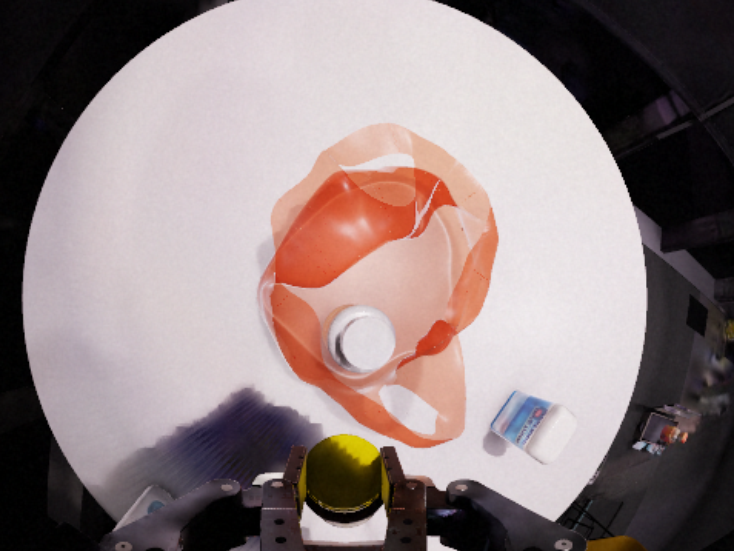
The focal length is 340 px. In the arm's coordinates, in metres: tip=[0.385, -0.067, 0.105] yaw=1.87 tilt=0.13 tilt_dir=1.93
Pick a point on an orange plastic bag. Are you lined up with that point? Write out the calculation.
Orange plastic bag: at (379, 217)
Going straight down, the gripper lands at: (342, 457)
Offset right in the image: about 0.040 m
Offset up in the image: about 0.146 m
Image right, in the arm's axes = (cos(yaw), sin(yaw)) = (cos(1.87), sin(1.87)) = (-0.295, 0.956)
Image up, in the arm's axes = (-sin(yaw), cos(yaw)) = (-0.956, -0.295)
Move = offset right * image right + offset up * image up = 0.040 * (-0.295, 0.956) + 0.146 * (-0.956, -0.295) = (-0.151, -0.005) m
Target = tip + move = (0.385, -0.067) + (-0.151, -0.005) = (0.234, -0.072) m
Length of the move = sqrt((-0.151)^2 + (-0.005)^2) = 0.151 m
Lined up (within 0.02 m)? 0.151 >= 0.02, so no
